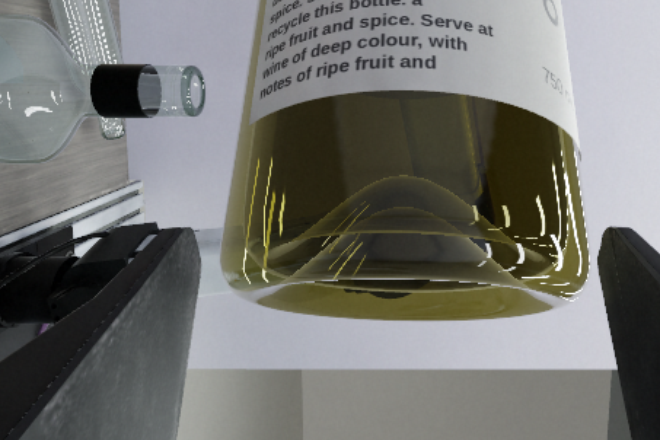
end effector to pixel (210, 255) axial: 29.9 cm
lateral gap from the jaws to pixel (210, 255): Left: 16.2 cm
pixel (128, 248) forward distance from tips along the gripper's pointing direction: 30.7 cm
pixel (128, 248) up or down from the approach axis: Down
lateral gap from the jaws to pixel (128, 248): Left: 23.8 cm
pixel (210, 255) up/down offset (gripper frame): Down: 17.2 cm
